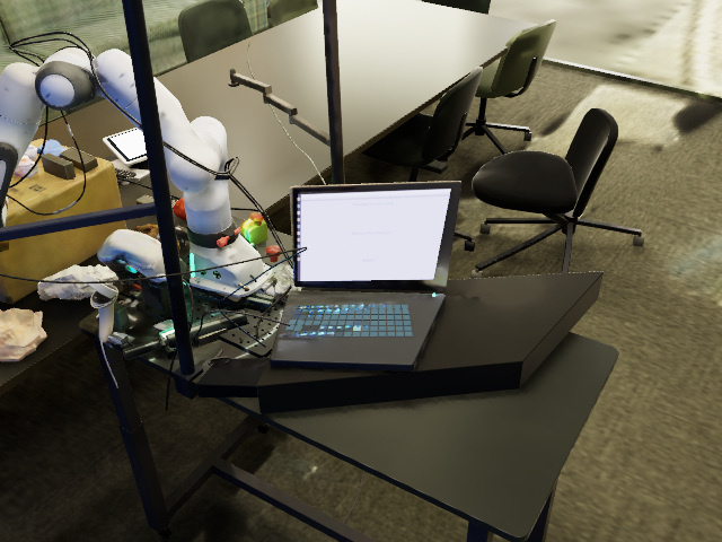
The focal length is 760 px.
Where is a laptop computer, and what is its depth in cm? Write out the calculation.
Position in the image: (386, 217)
Edge pixels: (292, 235), (453, 235)
Apparent size = 453 − 292 = 161 px
Real size ≈ 37.2 cm
Depth = focal length × real size ÷ apparent size = 760 × 37.2 ÷ 161 = 175.6 cm
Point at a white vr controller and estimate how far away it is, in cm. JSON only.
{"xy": [102, 304], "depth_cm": 181.8}
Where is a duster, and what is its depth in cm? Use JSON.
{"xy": [55, 164], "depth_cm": 228.0}
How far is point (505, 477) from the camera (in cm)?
151.6
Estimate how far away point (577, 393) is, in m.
1.70
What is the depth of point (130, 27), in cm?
125.9
